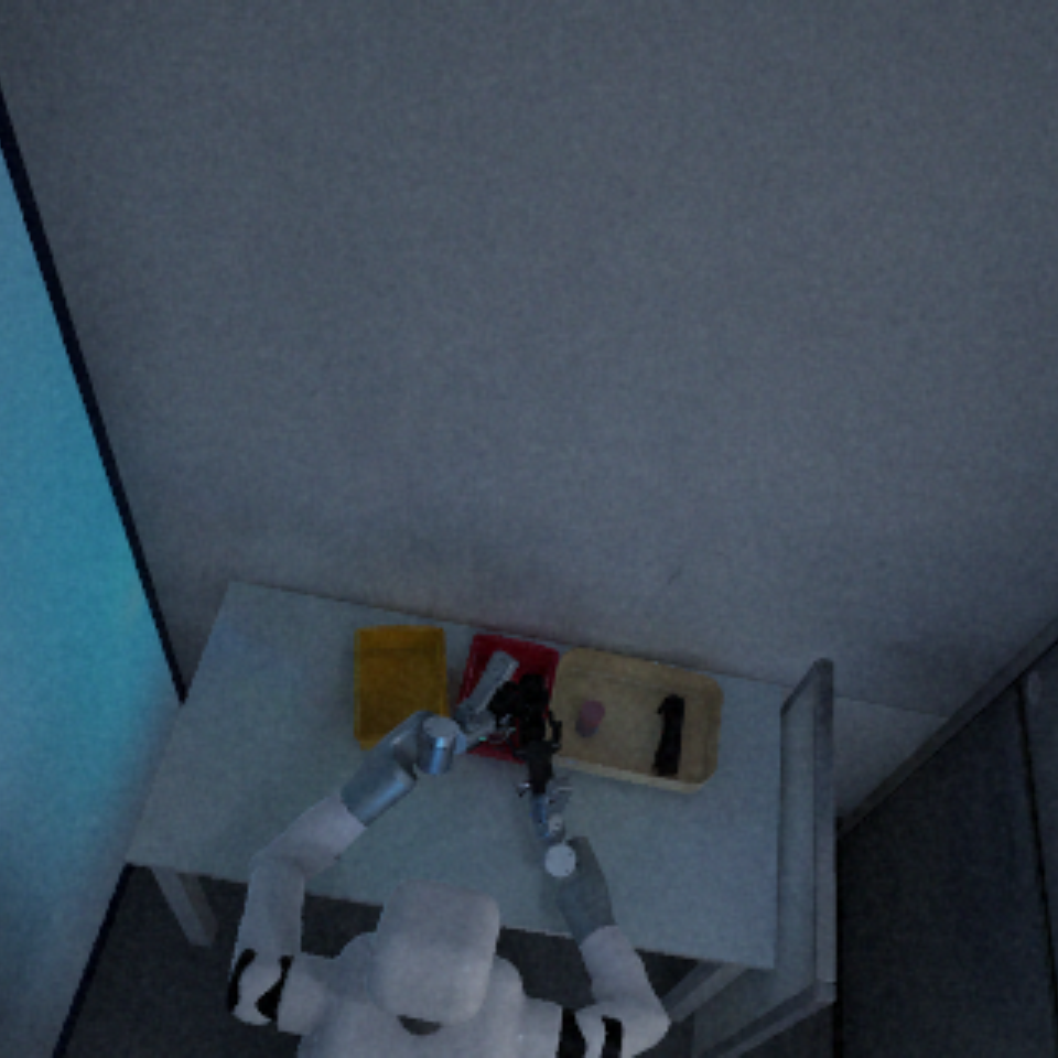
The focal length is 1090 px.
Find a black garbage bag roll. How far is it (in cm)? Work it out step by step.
Location: (676, 712)
Opposite edges: (665, 773), (673, 694)
Size in the image = sqrt((673 - 665)**2 + (773 - 694)**2) = 79 px
True size ~ 17.1 cm
Depth = focal length * true size / size in the image = 1090 * 17.1 / 79 = 235.9 cm
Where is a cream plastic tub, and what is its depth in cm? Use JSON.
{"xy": [639, 732], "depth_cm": 228.0}
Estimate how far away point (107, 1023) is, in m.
2.454
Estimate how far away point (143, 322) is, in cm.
169.2
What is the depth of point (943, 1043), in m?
2.175
